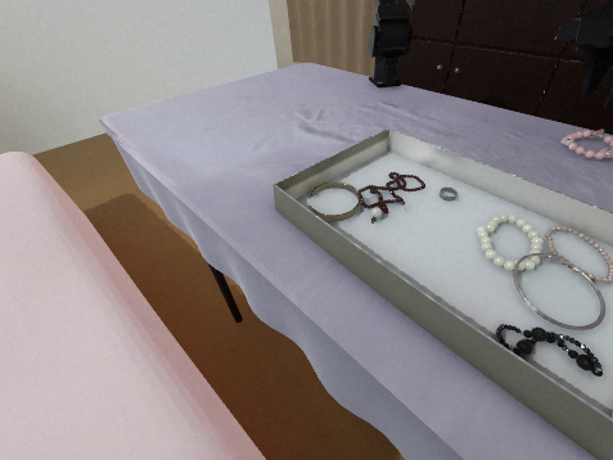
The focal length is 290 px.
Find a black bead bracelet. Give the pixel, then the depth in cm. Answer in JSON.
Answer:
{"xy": [585, 364], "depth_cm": 18.6}

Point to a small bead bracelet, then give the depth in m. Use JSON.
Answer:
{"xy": [608, 278], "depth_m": 0.233}

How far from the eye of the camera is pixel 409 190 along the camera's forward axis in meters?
0.357

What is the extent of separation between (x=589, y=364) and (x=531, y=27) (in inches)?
55.04

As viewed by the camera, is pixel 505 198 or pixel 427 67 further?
pixel 427 67

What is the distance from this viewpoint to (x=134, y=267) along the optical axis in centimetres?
137.1

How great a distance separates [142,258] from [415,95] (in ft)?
4.348

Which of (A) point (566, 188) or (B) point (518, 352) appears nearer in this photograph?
(B) point (518, 352)

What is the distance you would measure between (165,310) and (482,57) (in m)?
1.710

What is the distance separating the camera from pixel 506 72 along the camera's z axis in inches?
44.70

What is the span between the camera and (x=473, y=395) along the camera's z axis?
0.193m

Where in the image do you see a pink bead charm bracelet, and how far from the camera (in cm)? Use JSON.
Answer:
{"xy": [605, 152], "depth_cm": 37.4}

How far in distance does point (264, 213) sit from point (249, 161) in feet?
0.440

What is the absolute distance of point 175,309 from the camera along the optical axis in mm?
1192

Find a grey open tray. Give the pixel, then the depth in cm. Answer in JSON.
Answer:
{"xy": [453, 298], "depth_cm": 24.4}

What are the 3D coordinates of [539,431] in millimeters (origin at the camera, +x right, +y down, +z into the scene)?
(150, 128, 174)

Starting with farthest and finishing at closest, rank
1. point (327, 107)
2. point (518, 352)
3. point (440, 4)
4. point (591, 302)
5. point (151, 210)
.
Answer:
point (151, 210) > point (440, 4) > point (327, 107) > point (591, 302) > point (518, 352)

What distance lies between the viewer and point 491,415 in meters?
0.184

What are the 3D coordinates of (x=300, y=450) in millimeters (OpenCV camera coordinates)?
(-9, 589, 817)

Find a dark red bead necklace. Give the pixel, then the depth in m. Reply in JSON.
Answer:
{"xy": [384, 208], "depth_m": 0.333}

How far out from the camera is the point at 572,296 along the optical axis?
231 millimetres

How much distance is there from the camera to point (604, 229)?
26.2 centimetres

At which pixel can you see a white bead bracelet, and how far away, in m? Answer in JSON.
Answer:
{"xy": [496, 220], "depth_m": 0.296}
